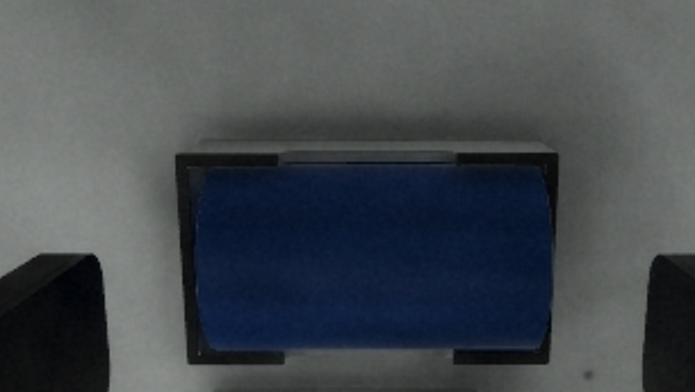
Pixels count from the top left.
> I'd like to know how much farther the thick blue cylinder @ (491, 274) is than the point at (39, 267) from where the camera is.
0.03 meters.
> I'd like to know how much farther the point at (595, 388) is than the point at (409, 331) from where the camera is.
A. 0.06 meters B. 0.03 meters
B
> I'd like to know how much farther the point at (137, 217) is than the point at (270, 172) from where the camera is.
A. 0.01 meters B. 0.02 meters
B
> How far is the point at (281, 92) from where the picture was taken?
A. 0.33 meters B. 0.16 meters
B
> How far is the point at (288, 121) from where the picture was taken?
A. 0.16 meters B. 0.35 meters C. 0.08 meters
A
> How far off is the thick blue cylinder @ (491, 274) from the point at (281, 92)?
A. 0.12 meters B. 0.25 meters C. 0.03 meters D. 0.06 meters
D
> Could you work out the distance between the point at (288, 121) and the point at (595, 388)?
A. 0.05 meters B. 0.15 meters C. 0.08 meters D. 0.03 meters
C
